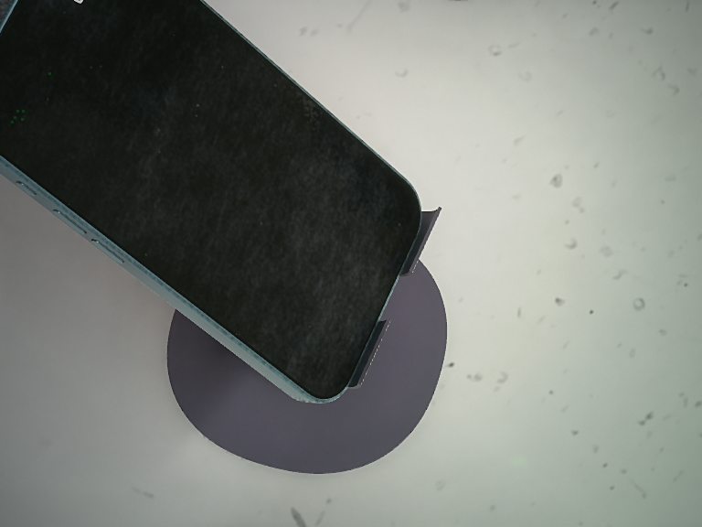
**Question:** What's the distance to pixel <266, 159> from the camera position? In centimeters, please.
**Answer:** 65.7

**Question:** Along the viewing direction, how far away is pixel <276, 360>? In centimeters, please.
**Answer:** 65.8

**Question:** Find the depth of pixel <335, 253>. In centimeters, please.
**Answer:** 67.3

